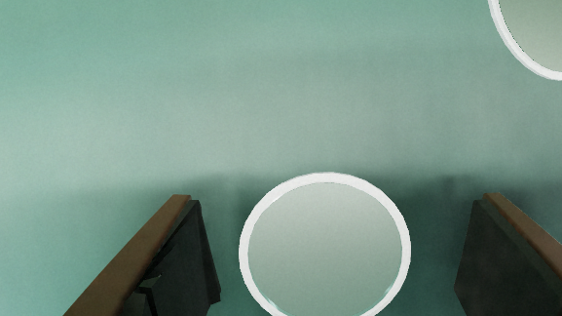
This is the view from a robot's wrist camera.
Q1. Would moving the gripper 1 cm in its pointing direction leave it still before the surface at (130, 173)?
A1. yes

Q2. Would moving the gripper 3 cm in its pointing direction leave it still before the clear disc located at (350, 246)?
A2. no

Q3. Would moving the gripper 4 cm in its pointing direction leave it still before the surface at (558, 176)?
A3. no

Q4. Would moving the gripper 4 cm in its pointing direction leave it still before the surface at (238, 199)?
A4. no

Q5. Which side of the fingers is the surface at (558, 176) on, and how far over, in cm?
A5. 7.1 to the right

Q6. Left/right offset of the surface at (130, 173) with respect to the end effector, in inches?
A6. 2.3 to the left

